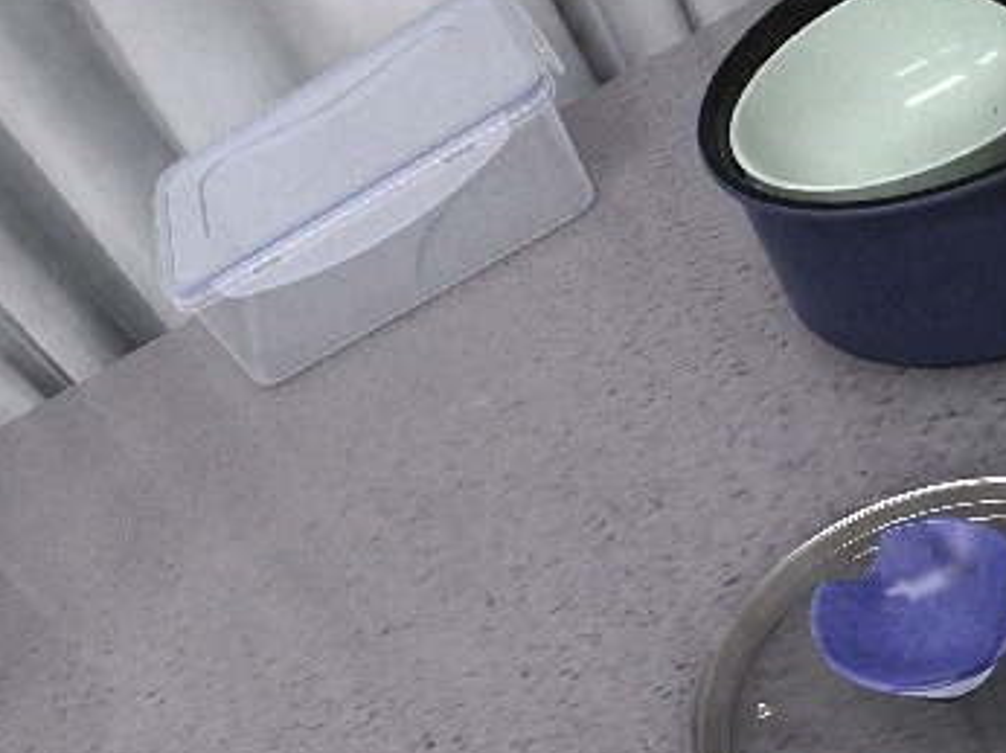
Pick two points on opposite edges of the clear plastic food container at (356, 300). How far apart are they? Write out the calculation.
Physical span ≈ 18.9 cm
Edges: (227, 350), (571, 142)
Span in pixels = √((571 − 227)² + (350 − 142)²) = 402 px
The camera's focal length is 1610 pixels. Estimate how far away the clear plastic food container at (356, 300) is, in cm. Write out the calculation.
Depth = focal length × physical span ÷ span in pixels = 1610 × 18.9 ÷ 402 = 75.7 cm
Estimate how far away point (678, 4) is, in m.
0.836
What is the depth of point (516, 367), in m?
0.705
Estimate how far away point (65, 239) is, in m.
0.927
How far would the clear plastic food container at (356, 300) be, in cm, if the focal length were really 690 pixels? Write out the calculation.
Depth = focal length × physical span ÷ span in pixels = 690 × 18.9 ÷ 402 = 32.4 cm
